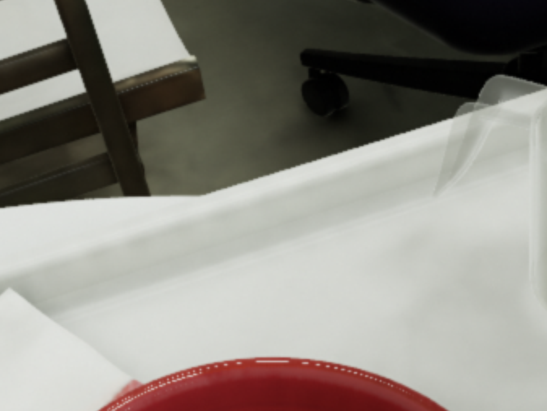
Subtracting the depth of pixel (x=239, y=393) from that of pixel (x=380, y=72) gives 1391 mm.
Measured from the camera, pixel (x=400, y=294) is 564 mm away.
The depth of pixel (x=242, y=153) is 1898 mm.
The Euclidean distance from pixel (x=231, y=385) to pixel (x=400, y=294) measures 138 mm.
The distance from pixel (x=148, y=301) to pixel (x=380, y=72) is 1313 mm.
In this photo, of pixel (x=231, y=385) and pixel (x=148, y=301), the one closer to the camera is pixel (x=231, y=385).
